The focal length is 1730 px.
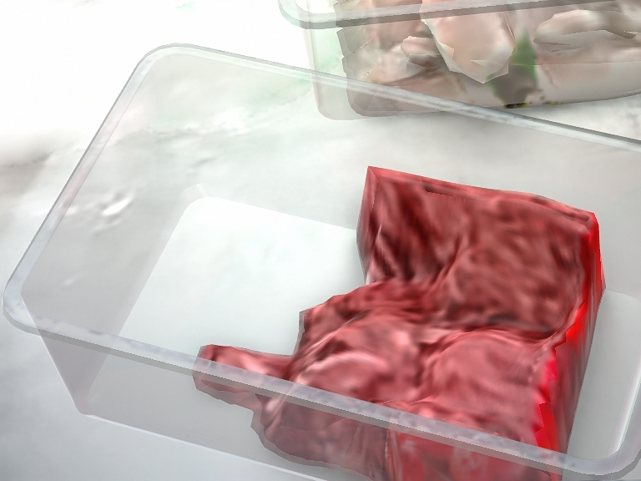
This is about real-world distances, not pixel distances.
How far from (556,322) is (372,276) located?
7.1cm

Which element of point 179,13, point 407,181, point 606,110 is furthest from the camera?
point 179,13

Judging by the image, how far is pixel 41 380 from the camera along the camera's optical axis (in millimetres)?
569

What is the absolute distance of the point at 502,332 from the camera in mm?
532

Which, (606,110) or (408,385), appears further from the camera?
(606,110)

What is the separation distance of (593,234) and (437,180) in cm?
5.4

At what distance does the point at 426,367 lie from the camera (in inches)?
20.88

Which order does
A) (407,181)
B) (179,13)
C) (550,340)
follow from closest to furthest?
(550,340)
(407,181)
(179,13)

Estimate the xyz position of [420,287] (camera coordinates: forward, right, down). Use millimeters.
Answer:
(567, 33, 15)

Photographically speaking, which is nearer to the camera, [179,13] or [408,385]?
[408,385]

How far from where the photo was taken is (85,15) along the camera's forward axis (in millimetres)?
683

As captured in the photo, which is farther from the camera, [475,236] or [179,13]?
[179,13]

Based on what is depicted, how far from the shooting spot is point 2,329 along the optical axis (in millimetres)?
583

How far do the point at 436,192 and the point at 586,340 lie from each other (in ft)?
0.222

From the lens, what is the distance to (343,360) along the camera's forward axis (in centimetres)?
54.0

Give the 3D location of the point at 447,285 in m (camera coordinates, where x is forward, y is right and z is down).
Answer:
(0.555, 0.041, 0.014)

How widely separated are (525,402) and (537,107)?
0.524ft

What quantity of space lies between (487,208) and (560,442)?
0.259 ft

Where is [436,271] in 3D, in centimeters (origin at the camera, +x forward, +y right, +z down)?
(56.7, 3.8, 1.0)

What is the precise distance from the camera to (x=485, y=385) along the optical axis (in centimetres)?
51.6

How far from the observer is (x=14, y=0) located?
0.691 meters

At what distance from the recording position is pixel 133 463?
1.791 ft
